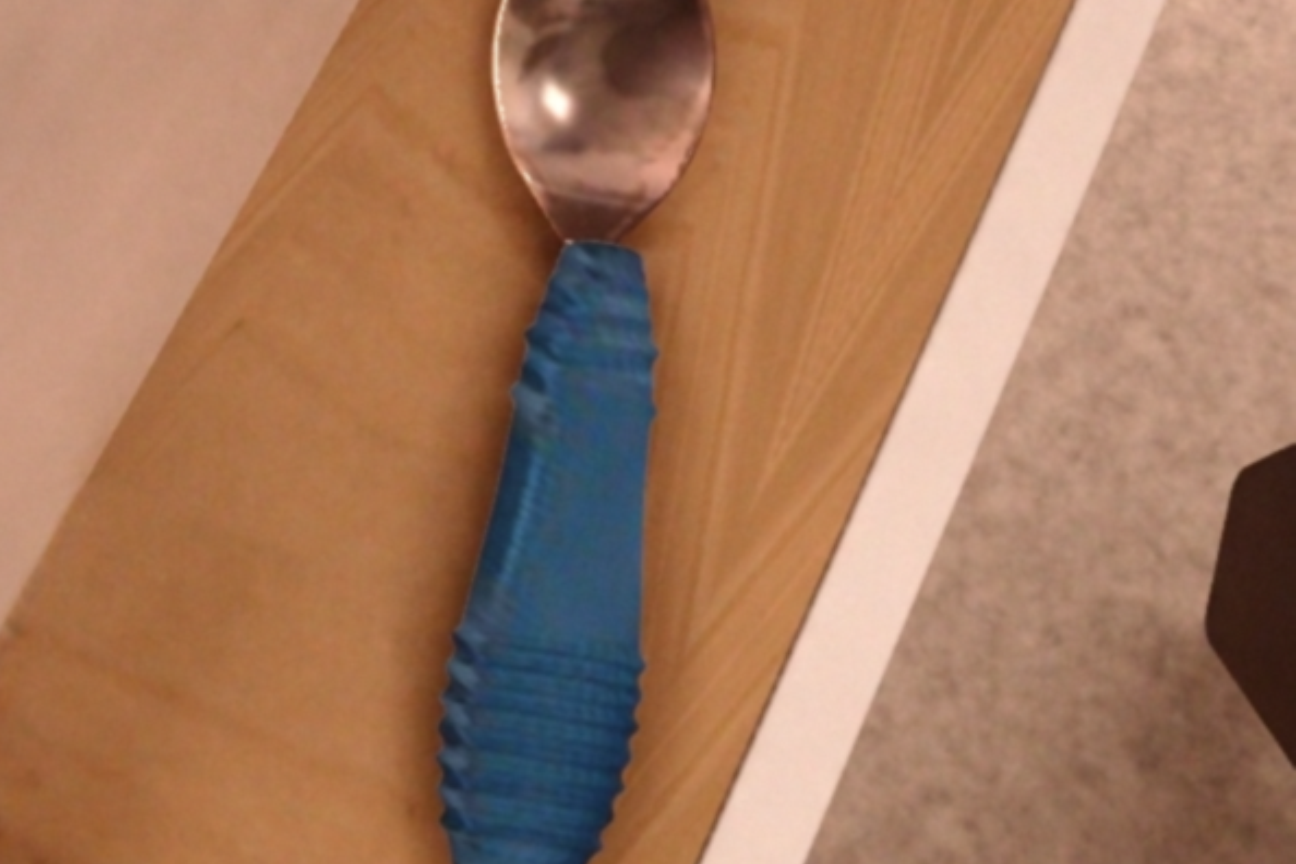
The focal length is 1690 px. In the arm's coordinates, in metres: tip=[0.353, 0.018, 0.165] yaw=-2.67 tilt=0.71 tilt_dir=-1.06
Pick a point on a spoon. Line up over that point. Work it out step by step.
Spoon: pixel (572, 694)
Where the gripper would land: (554, 678)
Error right in the image: about 0.002 m
Error up in the image: about -0.002 m
Image right, in the arm's axes = (cos(yaw), sin(yaw)) = (cos(-2.67), sin(-2.67)) = (-0.891, -0.454)
Image up, in the arm's axes = (-sin(yaw), cos(yaw)) = (0.454, -0.891)
Move = error right * image right + error up * image up = 0.002 * (-0.891, -0.454) + (-0.002) * (0.454, -0.891) = (-0.003, 0.001) m
Target = tip + move = (0.353, 0.018) + (-0.003, 0.001) = (0.350, 0.019) m
Distance to move = sqrt((-0.003)^2 + 0.001^2) = 0.003 m
Lined up before the move (within 0.02 m)? 0.003 < 0.02, so yes
